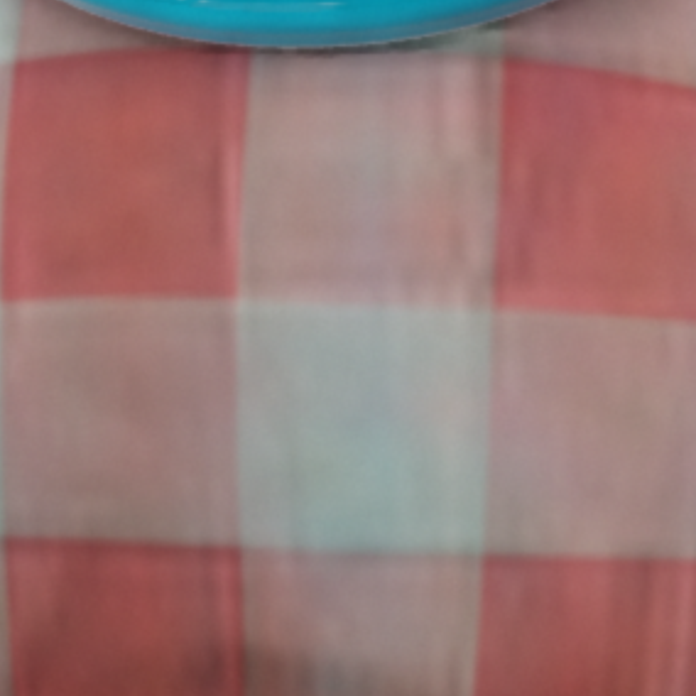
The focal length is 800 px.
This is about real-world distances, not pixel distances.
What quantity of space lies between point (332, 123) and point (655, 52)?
0.042m

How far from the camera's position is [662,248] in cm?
9.3

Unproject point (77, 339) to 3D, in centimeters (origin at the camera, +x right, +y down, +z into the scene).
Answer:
(-3.4, -0.2, 9.6)

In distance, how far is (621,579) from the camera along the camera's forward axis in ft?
0.309

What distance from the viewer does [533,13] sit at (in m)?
0.094

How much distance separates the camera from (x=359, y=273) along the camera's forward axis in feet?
0.309

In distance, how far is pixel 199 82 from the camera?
95 mm

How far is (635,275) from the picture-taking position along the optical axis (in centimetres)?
9.3

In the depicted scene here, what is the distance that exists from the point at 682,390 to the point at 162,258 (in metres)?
0.066

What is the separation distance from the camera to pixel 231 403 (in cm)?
9.6

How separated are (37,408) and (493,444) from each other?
0.057 metres

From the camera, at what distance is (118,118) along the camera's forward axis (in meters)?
0.096

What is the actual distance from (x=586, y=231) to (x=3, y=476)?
7.9cm

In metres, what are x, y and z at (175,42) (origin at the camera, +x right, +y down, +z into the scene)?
(-0.022, -0.039, 0.096)

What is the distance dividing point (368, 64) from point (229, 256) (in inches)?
1.13

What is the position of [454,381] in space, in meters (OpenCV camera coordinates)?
(0.013, 0.004, 0.094)

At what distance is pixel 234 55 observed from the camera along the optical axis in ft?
0.312
